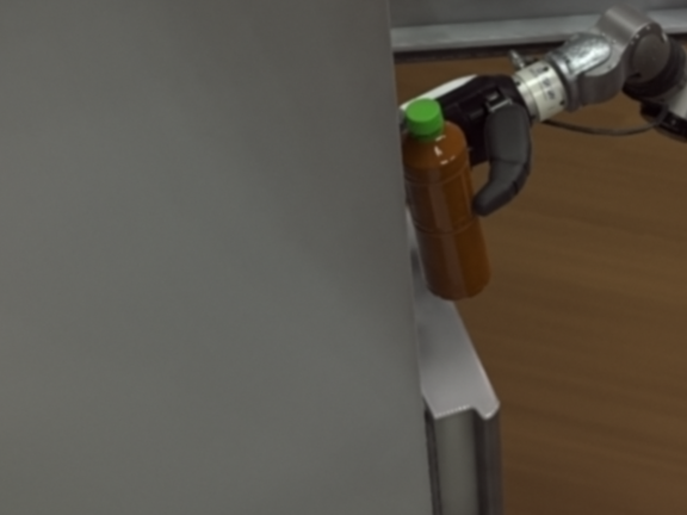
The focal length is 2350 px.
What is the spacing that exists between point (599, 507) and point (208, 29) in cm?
173.3

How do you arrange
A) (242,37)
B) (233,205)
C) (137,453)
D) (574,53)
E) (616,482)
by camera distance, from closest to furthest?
(242,37), (233,205), (137,453), (574,53), (616,482)

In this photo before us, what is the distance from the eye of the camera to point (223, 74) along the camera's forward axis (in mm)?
1736

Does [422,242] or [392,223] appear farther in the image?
[422,242]

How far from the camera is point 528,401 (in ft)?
11.278

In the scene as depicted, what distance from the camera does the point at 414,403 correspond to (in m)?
2.072

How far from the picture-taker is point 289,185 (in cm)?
183.7

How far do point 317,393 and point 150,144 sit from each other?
0.351m

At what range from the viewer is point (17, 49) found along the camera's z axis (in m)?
1.654

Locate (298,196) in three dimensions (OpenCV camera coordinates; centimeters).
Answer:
(-3.5, -4.8, 184.8)

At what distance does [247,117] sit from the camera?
1.773 metres

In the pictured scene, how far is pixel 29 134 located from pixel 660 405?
186.2 centimetres

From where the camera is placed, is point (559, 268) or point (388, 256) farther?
point (559, 268)

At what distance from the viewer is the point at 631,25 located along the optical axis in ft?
7.084

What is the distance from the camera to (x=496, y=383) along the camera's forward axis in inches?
136.47

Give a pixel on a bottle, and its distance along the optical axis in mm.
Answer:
(449, 213), 2038 mm

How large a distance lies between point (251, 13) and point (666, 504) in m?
1.744

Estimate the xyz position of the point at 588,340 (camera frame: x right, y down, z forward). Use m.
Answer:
(0.367, 0.124, 3.512)
